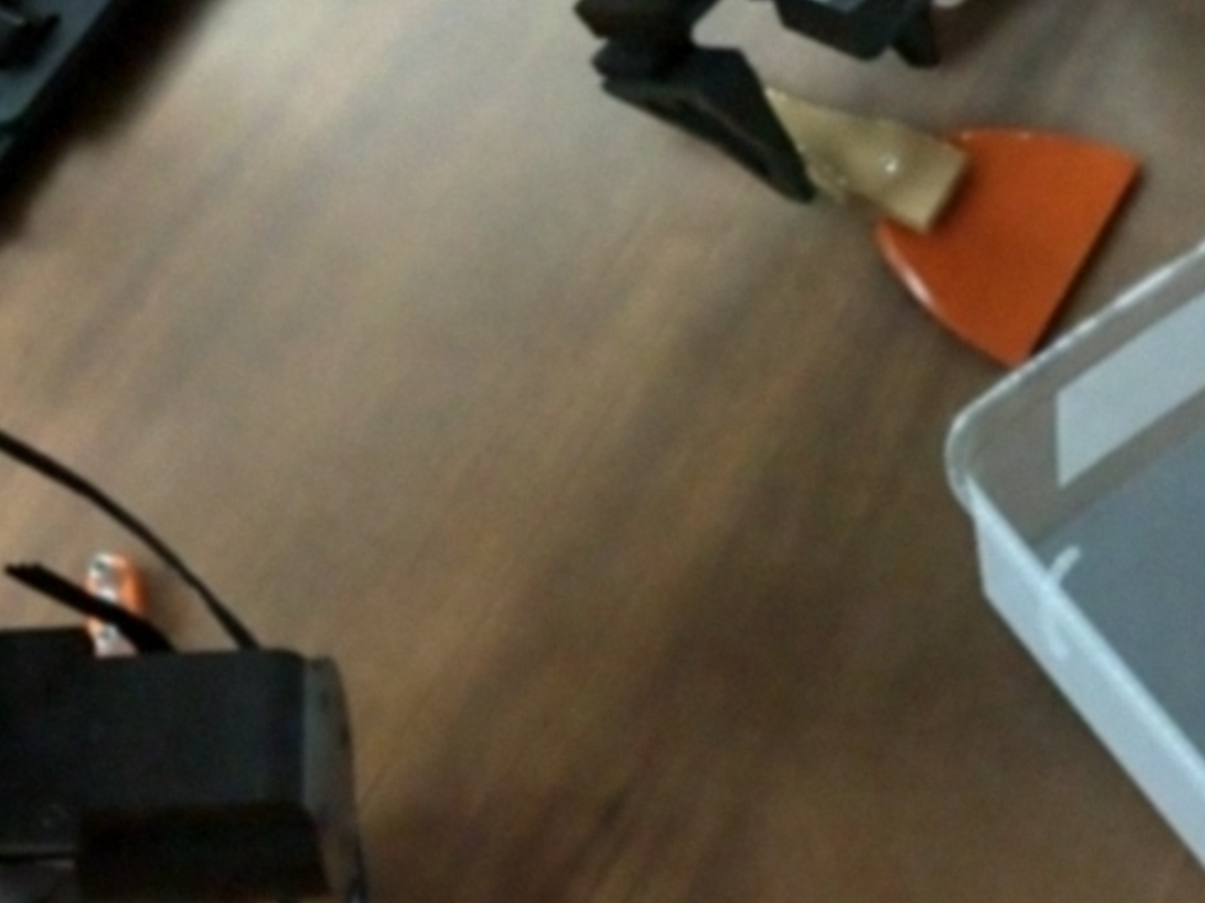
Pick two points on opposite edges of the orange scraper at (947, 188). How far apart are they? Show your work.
Physical size ≈ 12.2 cm
Endpoints: (791, 98), (1079, 265)
Apparent size = √((1079 - 791)² + (265 - 98)²) = 333 px
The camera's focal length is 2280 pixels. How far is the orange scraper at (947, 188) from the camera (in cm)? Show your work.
Distance = focal length · physical size / apparent size = 2280 · 12.2 / 333 = 83.5 cm
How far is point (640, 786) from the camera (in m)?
0.733
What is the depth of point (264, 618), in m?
0.782
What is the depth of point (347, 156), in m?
0.884
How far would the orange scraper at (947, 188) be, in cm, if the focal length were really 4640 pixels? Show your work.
Distance = focal length · physical size / apparent size = 4640 · 12.2 / 333 = 170.0 cm
